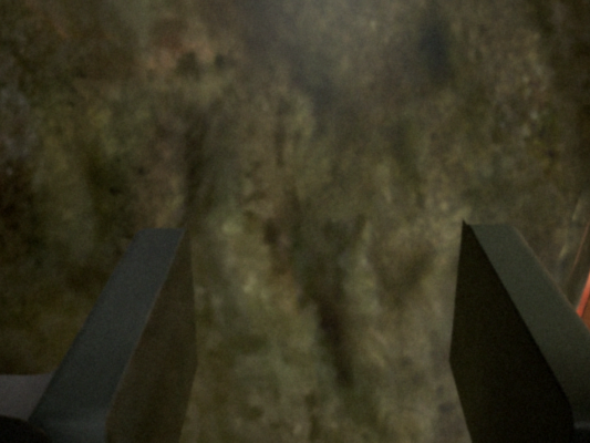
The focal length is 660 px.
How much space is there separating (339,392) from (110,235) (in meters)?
0.108

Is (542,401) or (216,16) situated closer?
(542,401)

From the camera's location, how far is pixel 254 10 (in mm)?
270

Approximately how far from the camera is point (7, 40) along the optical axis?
27.0 centimetres

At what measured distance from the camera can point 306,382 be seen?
0.256 metres

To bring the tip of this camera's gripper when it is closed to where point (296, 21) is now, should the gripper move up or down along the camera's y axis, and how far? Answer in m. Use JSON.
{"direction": "up", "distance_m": 0.091}

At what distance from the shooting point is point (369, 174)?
0.864ft

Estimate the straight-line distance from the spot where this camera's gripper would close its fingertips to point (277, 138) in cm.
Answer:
18.3

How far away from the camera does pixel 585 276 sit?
0.265 m

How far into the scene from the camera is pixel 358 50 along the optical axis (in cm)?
26.8

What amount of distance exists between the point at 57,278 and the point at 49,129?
0.196 feet

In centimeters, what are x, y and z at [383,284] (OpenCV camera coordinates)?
(3.5, 2.4, 25.9)

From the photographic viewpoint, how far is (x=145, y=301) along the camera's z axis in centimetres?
6.4

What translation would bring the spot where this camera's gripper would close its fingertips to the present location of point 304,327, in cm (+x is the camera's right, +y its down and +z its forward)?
(0.0, 3.2, 17.0)

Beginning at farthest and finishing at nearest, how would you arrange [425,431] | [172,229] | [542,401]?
[425,431] → [172,229] → [542,401]

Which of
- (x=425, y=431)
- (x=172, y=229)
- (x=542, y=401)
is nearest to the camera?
(x=542, y=401)

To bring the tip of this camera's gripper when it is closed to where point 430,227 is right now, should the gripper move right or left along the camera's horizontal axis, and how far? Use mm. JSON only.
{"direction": "right", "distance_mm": 49}

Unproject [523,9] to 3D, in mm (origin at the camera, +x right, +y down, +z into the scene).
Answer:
(93, -87, 269)

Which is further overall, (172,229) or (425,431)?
(425,431)

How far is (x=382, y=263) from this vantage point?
0.853ft

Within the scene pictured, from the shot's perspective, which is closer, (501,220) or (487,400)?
(487,400)

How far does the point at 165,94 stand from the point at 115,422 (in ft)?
0.750

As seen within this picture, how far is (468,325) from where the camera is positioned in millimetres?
79

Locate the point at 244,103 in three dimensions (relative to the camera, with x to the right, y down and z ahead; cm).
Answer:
(-2.0, -4.7, 26.6)

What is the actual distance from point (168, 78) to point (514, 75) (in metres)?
0.139

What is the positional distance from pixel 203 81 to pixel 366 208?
0.083m
